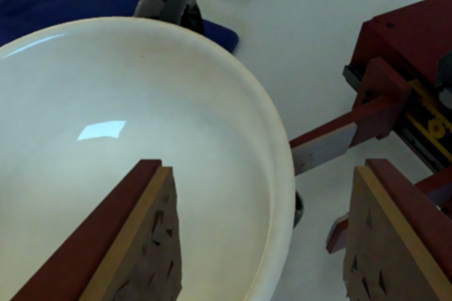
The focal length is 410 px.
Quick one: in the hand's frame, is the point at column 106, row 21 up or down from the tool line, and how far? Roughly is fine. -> up 3 cm
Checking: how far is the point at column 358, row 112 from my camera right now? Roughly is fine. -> 19 cm
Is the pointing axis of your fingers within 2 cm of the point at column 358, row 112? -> no
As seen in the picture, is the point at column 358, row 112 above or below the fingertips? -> above
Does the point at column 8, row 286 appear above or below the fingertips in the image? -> below
